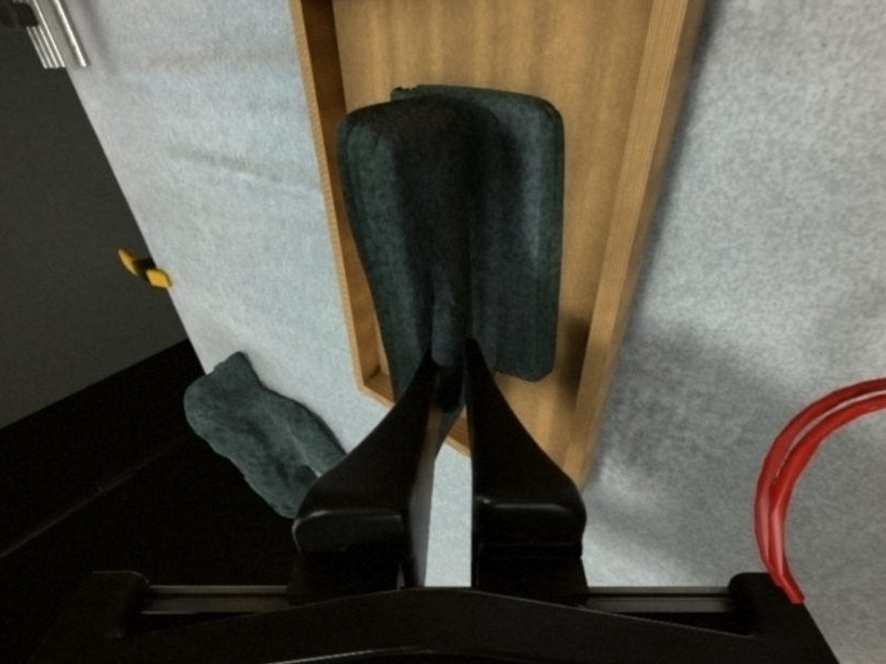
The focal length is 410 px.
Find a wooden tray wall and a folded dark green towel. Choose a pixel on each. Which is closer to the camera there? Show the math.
Wooden tray wall: pixel (651, 155), depth ~ 12.0 cm
Folded dark green towel: pixel (463, 169), depth ~ 15.0 cm
Depths: 12.0 < 15.0
Answer: wooden tray wall
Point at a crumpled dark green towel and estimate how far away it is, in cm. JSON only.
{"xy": [276, 422], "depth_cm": 46.0}
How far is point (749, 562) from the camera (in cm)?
19.2
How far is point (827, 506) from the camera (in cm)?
16.0
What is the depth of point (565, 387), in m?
0.20
